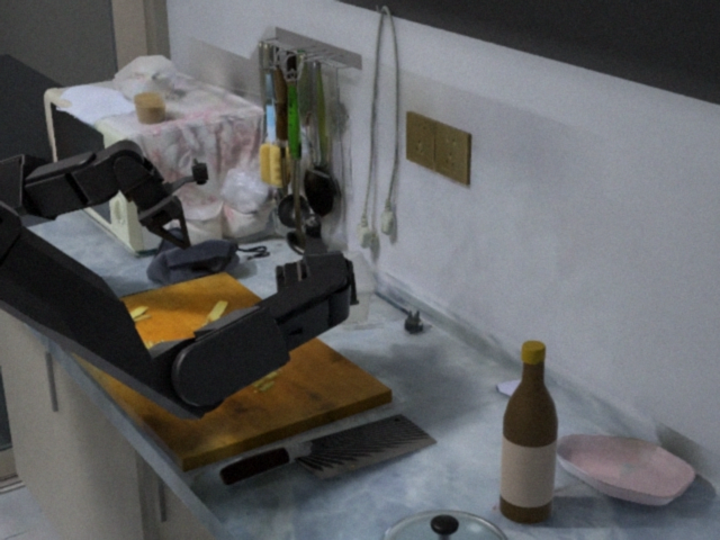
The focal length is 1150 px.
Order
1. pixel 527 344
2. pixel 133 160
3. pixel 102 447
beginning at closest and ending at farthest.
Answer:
pixel 527 344, pixel 133 160, pixel 102 447

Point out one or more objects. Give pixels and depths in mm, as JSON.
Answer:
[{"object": "pink dish", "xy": [613, 462], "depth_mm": 1628}, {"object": "plastic bag", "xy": [245, 191], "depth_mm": 2334}, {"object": "dark steel cleaver", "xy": [396, 441], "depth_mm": 1682}, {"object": "yellow foam headed brush", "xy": [271, 178], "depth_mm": 2232}, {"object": "dark ladle", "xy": [298, 246], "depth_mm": 2240}, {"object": "dark sauce bottle", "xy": [522, 465], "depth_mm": 1462}]

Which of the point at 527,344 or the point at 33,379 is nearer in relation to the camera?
the point at 527,344

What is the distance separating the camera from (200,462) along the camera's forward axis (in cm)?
162.8

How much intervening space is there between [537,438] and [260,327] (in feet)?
1.275

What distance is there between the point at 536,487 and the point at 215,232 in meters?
1.085

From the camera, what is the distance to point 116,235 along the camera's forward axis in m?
2.401

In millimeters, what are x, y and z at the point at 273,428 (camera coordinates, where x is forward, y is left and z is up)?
(1686, 126, -231)

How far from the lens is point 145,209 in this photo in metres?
1.892

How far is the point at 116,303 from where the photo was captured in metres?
1.443

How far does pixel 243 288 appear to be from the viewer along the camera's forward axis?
2.147 meters

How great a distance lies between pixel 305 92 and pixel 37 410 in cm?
93.7

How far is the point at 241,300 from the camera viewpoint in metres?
2.096

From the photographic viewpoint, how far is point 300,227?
2194 mm

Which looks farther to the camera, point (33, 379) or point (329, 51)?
point (33, 379)

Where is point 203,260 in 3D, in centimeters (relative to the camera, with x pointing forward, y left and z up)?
(220.1, 30.0, 1.8)

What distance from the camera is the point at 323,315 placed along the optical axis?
5.356 ft

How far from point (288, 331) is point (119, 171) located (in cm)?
45.2
